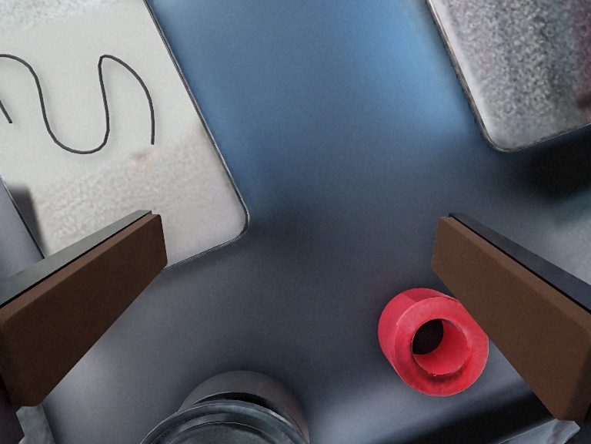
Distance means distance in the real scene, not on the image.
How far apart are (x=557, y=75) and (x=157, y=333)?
0.170 meters

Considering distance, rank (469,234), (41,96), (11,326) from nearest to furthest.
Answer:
(11,326) < (469,234) < (41,96)

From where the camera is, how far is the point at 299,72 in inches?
4.45

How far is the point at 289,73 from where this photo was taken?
11.3 cm

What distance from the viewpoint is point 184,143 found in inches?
4.25

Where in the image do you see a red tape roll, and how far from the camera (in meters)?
[463,341], 0.098 meters

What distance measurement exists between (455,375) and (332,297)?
4.4 cm

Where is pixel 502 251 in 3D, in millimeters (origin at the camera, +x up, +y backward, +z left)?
(-6, -60, -40)

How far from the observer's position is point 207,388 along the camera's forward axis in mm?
102

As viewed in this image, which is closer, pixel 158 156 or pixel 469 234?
pixel 469 234

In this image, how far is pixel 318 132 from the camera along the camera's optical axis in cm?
11.3

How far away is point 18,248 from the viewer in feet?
0.364

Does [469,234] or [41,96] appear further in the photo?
[41,96]

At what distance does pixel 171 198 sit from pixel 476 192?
10.9cm

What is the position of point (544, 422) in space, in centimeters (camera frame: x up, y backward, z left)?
(-7.2, -11.2, -9.0)

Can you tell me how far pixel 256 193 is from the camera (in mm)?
112

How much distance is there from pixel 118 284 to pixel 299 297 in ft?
0.205

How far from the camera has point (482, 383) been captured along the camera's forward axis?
11.1 cm
